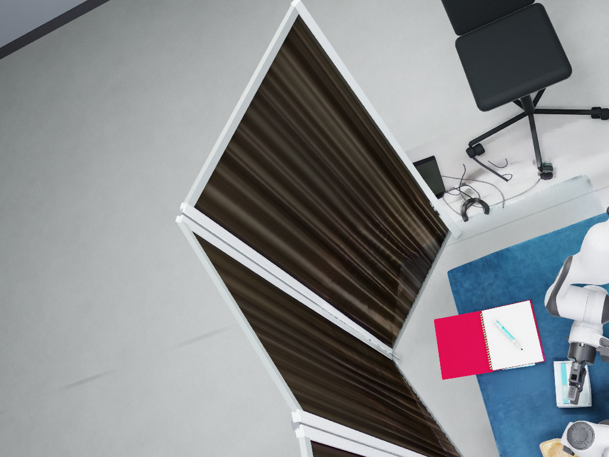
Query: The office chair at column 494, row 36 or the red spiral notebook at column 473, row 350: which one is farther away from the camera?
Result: the office chair
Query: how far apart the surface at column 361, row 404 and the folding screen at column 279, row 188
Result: 0.67 m
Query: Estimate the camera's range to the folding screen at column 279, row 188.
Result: 2.19 m
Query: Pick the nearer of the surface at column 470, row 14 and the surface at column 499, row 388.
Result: the surface at column 499, row 388
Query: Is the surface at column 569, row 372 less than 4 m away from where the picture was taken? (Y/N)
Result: Y
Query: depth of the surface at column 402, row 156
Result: 2.73 m
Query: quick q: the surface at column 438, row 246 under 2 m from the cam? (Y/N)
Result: N
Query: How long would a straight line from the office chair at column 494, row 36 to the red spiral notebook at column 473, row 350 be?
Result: 1.44 m
